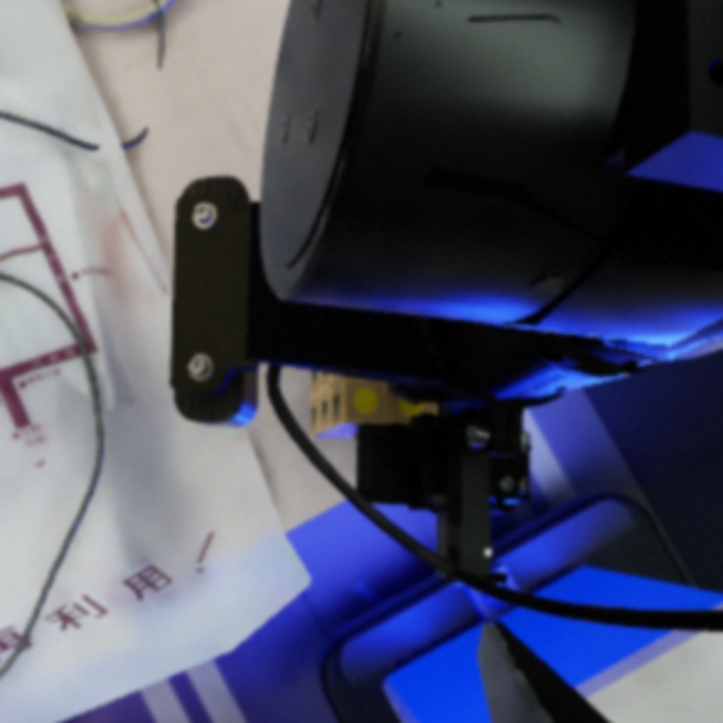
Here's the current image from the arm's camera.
In camera coordinates, point (200,640) has a depth of 0.299 m.
Measured from the camera, point (215,625) is 0.301 m away.
From where the picture was taken, point (129,146) is about 0.346 m away.
Between point (608,544) and point (38,394), the one that comes first in depth is point (38,394).
Of point (372,716) and point (20,180), the shallower in depth is point (20,180).
